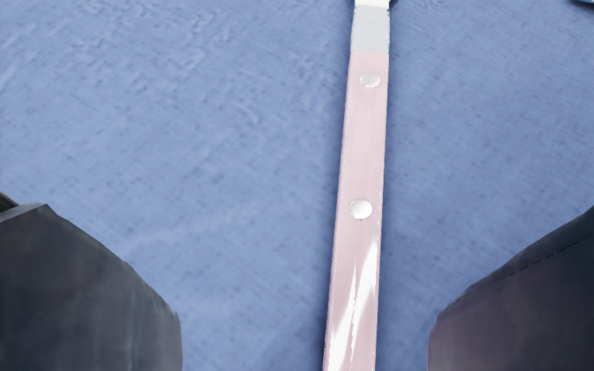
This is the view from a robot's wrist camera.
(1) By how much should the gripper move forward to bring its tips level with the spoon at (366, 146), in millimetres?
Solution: Approx. 84 mm.
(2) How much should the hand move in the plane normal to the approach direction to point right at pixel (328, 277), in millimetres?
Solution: Move 7 mm right and 28 mm down.
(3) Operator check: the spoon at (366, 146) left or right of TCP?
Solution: From what I can see, right.
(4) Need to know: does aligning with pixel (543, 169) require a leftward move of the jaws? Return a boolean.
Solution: False
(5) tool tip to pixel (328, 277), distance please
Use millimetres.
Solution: 66 mm in a straight line.
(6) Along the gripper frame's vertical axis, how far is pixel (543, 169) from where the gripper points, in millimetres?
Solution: Go 12 mm down.
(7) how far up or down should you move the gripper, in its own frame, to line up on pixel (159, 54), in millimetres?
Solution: Shift 16 mm up.
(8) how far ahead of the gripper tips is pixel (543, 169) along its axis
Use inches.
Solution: Pixel (543, 169) is 3.7 in ahead.
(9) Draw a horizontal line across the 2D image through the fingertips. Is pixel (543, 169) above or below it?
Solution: In the 2D image, pixel (543, 169) is above the fingertips.
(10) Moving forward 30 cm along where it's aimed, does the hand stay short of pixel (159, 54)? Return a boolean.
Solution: False
